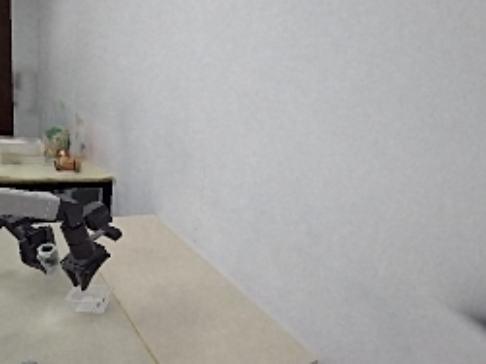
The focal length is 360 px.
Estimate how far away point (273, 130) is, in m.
1.205
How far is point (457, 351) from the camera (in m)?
0.788
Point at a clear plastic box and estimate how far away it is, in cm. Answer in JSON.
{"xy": [99, 293], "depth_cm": 116.0}
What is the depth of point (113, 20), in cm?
232.0
